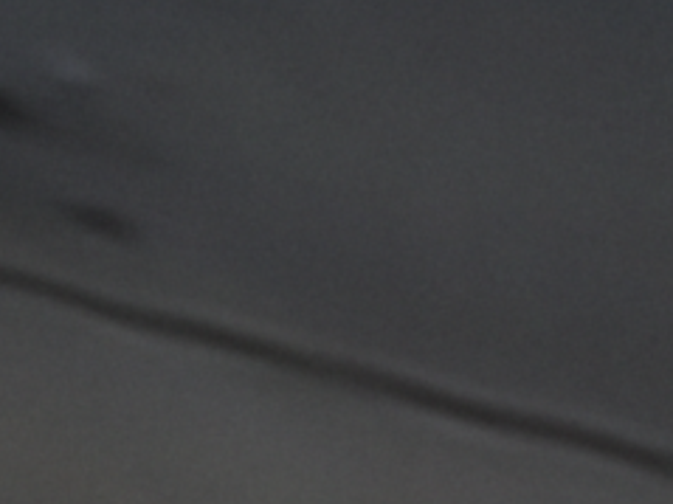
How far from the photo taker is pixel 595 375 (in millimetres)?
155

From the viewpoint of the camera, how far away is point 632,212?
0.457 ft

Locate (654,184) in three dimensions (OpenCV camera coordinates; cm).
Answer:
(1.7, -0.4, 13.6)

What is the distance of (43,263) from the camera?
6.75 inches

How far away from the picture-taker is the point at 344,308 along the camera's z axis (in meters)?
0.160

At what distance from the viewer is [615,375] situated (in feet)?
0.504

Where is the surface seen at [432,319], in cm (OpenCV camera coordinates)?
(0.6, 0.4, 15.7)

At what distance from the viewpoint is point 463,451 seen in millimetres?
169

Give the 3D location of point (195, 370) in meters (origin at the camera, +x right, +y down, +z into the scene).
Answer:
(-0.010, 0.008, 0.175)

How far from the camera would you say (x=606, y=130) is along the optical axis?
0.134 meters

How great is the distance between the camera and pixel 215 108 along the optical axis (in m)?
0.148

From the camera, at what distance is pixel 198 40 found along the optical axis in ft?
0.470
